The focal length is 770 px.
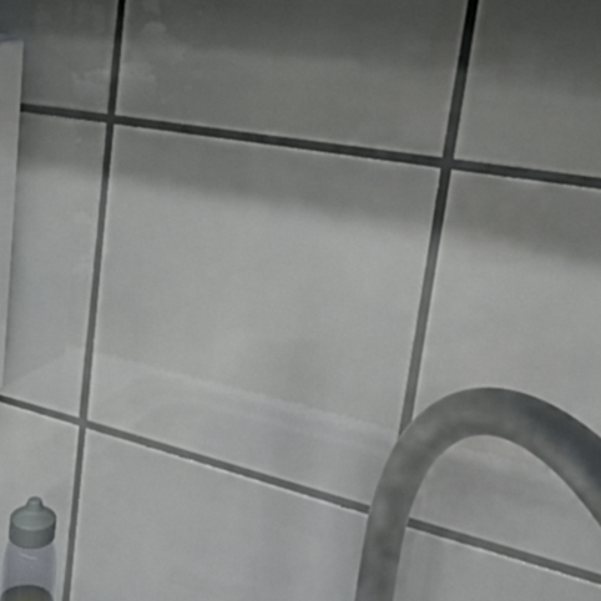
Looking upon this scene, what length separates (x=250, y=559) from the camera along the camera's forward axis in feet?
1.62

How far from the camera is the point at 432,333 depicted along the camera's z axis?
1.432 ft

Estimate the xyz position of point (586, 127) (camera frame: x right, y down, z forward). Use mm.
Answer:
(139, -87, 396)

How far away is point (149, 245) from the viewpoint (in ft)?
1.53

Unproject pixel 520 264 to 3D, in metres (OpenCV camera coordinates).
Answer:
(0.111, -0.020, 0.418)

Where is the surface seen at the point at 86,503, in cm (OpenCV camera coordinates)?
(-14.5, 13.5, 51.7)

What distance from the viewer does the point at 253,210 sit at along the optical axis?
446 mm

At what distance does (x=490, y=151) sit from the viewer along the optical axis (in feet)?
1.34

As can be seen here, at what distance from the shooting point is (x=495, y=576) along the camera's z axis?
17.97 inches

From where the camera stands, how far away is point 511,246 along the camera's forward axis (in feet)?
1.37

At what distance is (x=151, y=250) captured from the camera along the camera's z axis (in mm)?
468

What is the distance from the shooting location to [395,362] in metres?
0.45

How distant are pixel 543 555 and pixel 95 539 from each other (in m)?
0.27
